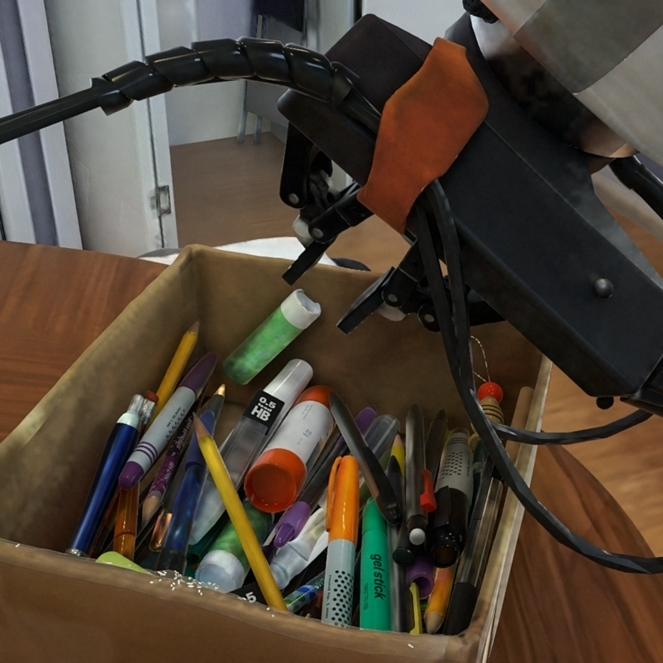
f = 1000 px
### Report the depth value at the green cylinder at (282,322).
20.8 in

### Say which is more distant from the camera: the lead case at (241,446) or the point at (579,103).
The lead case at (241,446)

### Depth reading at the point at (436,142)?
11.3 in

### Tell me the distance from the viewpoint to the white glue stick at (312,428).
19.8 in

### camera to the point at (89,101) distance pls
10.7 in

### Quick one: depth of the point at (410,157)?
11.2 in

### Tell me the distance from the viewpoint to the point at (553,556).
19.5 in

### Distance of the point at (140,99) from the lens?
11.0 in

